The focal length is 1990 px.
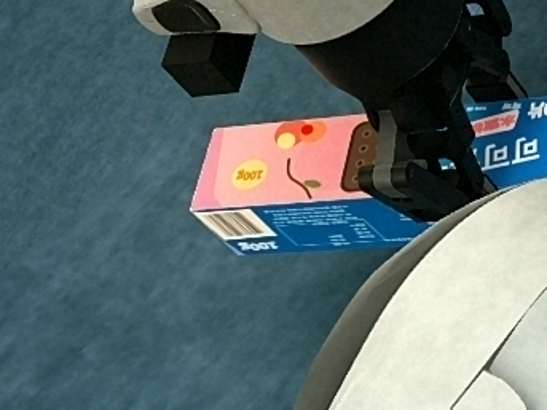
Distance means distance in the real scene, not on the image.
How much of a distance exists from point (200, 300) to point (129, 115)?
17.6 centimetres

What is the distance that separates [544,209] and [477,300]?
0.027m

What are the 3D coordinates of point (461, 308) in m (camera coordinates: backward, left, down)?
(-0.384, -0.036, 0.020)

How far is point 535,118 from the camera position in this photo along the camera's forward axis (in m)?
0.932

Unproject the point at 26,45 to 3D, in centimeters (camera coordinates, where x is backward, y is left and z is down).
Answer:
(-142.7, 17.5, -11.3)

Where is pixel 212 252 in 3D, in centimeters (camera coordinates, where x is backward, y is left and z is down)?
(-122.8, 3.7, 2.9)

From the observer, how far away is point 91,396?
3.990 ft

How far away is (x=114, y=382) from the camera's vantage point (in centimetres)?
121.3

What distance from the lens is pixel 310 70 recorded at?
126.9 centimetres

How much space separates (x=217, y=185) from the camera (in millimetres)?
1019

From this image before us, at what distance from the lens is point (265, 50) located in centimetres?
130.0

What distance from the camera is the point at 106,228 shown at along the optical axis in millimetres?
1287

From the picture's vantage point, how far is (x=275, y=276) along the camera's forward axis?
3.910 ft

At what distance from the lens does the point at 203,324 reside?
3.940 feet
